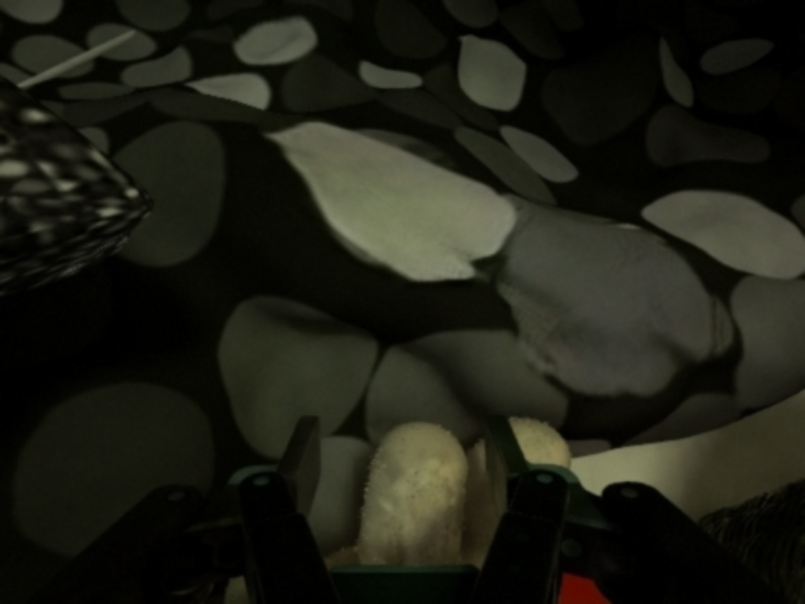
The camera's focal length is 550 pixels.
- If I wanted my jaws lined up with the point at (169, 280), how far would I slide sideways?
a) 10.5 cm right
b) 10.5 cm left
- b
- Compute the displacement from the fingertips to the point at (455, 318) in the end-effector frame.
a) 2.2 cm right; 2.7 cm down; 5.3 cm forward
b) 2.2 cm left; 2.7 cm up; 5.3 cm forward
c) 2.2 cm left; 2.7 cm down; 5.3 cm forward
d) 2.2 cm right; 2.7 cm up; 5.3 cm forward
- d
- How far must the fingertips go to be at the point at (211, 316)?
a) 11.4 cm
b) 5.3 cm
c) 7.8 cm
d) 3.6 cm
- a
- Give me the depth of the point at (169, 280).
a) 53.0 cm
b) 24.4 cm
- b
